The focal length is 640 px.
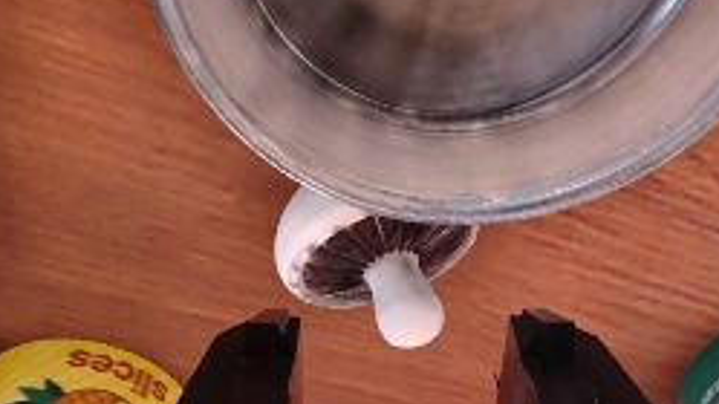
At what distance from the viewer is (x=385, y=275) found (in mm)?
128

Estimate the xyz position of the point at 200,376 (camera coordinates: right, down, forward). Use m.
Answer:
(-0.020, 0.021, 0.080)

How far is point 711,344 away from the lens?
0.18 meters

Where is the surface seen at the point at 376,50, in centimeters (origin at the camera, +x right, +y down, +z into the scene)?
(0.3, -3.0, 12.3)

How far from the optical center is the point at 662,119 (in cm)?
10.6

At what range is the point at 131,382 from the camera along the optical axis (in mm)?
177

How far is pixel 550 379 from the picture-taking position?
77mm

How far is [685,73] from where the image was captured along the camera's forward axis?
0.349ft

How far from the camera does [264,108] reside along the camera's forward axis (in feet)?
0.35

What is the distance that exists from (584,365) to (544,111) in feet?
0.20

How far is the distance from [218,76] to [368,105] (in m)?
0.04

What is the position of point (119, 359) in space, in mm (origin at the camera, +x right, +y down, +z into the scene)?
(-66, 43, 179)

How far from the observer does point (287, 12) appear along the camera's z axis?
0.12 meters

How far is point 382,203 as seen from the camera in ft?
0.36
